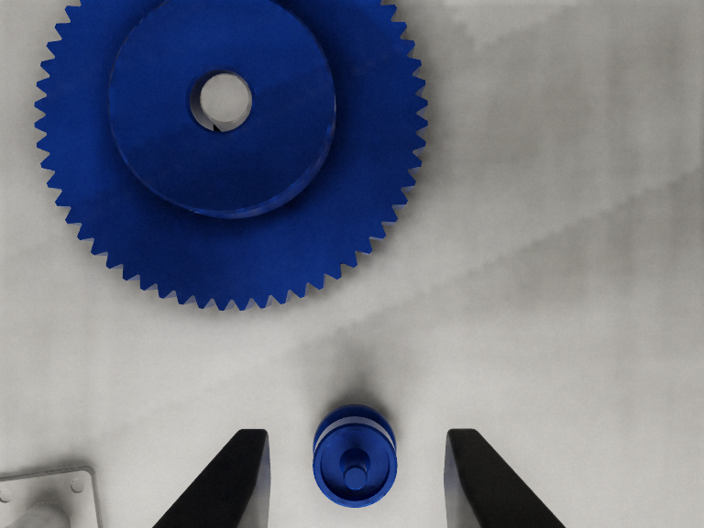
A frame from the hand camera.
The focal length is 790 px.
camera to point 610,87 distance pls
I need it in centimetres. Reply in plain English.
The estimated depth of point 610,87 from the camera is 13.6 centimetres.
camera to point 533,300 distance pls
I need it in centimetres. Reply in plain English.
The estimated depth of point 533,300 from the camera is 13.6 centimetres.
camera to point 640,237 distance pls
I need it in centimetres. Reply in plain English.
The estimated depth of point 640,237 from the camera is 13.6 centimetres.
camera to point 676,150 distance pls
I need it in centimetres. Reply in plain English.
The estimated depth of point 676,150 from the camera is 13.6 centimetres.
